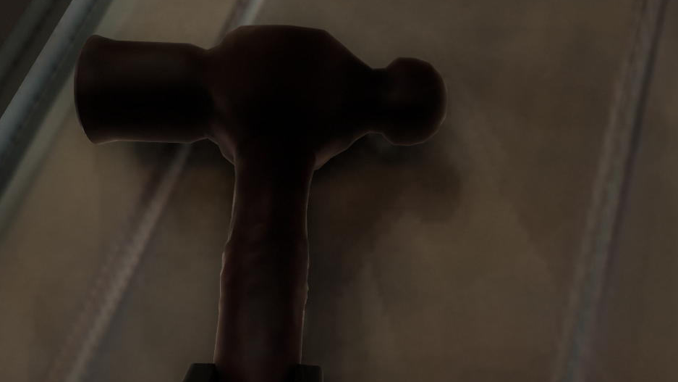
(1) From where the camera stands, is point (465, 65) or the ball peen hammer at pixel (294, 118) closer?
Solution: ball peen hammer at pixel (294, 118)
(2) From where the camera stands, is point (187, 155) or point (410, 73) closer?
Solution: point (410, 73)
(3) Give me the depth of point (188, 313). Answer in centimeters.
Solution: 20.3
(4) If I'm looking through this camera, how far away is point (459, 308)? Answer in centimeters.
Solution: 20.5
(5) i need the depth for point (178, 243)
Answer in centimeters.
Solution: 21.1
(6) I want to know how far point (77, 204) is from the camera. Answer in centimeters.
Solution: 21.6
